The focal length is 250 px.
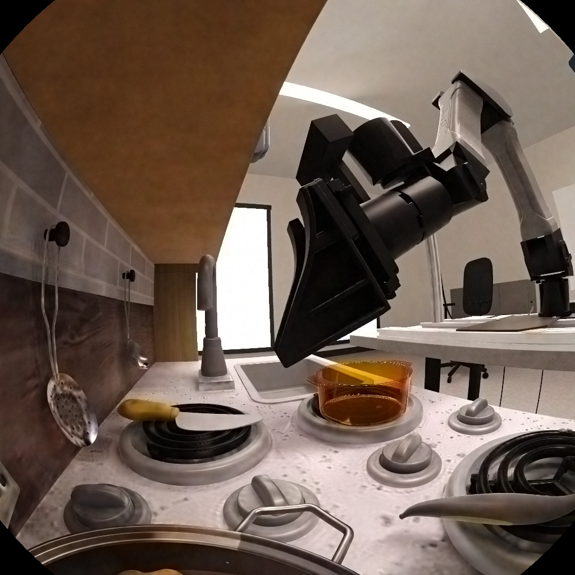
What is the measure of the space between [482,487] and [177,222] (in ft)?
1.247

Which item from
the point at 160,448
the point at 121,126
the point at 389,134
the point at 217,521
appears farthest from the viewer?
the point at 389,134

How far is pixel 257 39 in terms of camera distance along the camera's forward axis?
0.075 meters

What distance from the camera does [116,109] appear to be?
10.1 centimetres

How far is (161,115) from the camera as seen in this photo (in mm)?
117

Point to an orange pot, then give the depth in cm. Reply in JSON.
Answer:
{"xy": [341, 398], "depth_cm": 17.7}

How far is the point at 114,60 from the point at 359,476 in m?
0.276

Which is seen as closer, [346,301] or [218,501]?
[218,501]

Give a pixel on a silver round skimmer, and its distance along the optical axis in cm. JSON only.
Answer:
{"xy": [60, 388], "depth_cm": 11.6}

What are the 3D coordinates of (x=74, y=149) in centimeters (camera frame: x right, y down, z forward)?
(-15.6, -10.1, 12.1)

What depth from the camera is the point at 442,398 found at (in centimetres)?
24.0

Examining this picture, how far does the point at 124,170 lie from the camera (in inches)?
6.56

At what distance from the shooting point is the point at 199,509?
0.327 ft

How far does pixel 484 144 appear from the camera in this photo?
0.292 meters

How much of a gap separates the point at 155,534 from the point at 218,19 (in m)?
0.186

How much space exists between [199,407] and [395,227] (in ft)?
0.793

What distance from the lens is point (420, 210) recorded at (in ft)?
0.611

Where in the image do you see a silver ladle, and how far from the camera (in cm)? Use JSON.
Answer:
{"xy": [137, 361], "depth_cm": 31.0}

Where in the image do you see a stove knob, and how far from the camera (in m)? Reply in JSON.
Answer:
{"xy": [113, 506], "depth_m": 0.074}

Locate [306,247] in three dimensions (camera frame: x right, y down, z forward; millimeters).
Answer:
(13, -27, 174)

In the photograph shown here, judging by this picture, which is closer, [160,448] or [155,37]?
[155,37]
